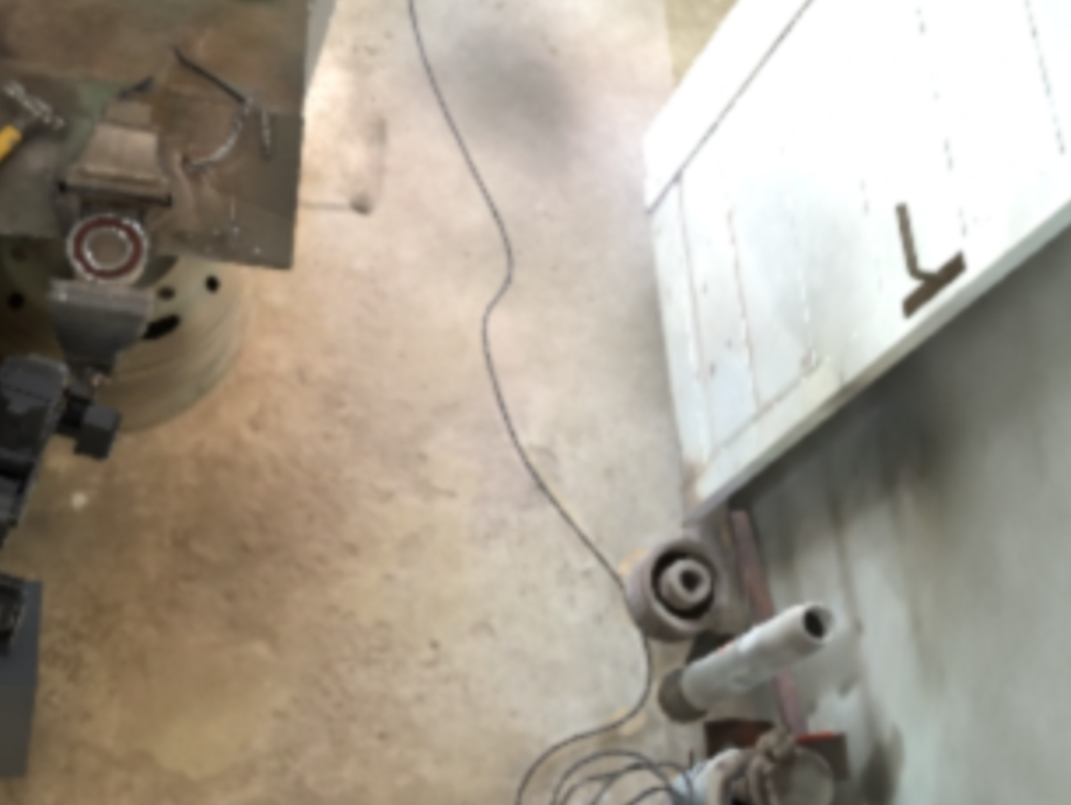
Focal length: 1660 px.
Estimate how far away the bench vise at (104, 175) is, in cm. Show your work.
True size ≈ 11.9 cm
Edges: (70, 171), (163, 184)
Size in pixels = √((163 - 70)² + (184 - 171)²) = 94 px
Distance from the camera = focal length · true size / size in pixels = 1660 · 11.9 / 94 = 210.1 cm
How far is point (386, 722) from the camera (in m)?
3.026
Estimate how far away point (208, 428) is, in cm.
318.3
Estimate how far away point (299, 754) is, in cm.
296.0
